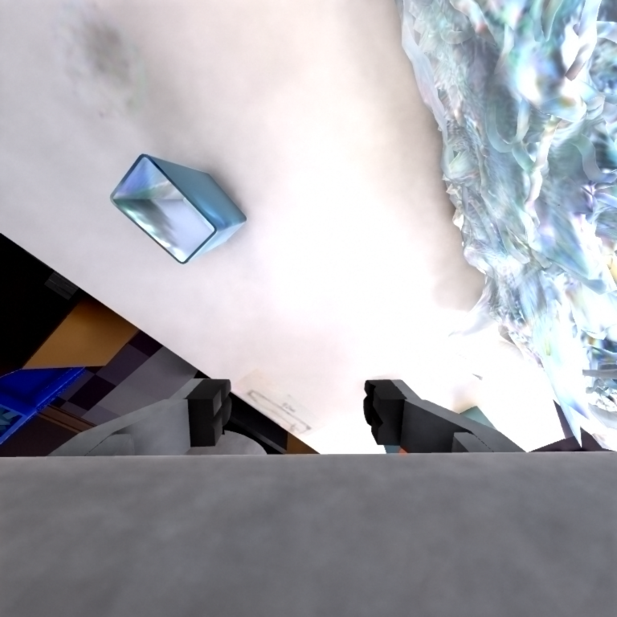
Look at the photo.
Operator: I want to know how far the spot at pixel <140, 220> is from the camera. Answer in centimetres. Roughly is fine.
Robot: 11 centimetres
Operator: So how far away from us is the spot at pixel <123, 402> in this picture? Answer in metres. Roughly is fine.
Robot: 1.19 metres
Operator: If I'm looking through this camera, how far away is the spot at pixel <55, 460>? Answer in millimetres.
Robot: 35 millimetres
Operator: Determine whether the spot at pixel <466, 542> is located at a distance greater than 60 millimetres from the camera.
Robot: Nope
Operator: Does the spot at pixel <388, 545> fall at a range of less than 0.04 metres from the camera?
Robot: Yep
